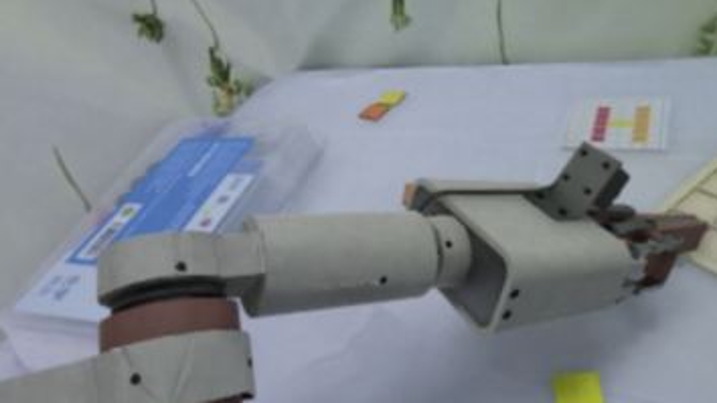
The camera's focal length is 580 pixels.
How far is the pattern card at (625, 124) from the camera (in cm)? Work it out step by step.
True size ≈ 8.2 cm
Edges: (569, 124), (667, 124)
Size in the image = 667 − 569 = 98 px
Distance from the camera = focal length × true size / size in the image = 580 × 8.2 / 98 = 48.5 cm
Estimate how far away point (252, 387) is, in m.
0.19
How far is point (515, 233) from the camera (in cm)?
26.2
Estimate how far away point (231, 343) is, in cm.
19.0
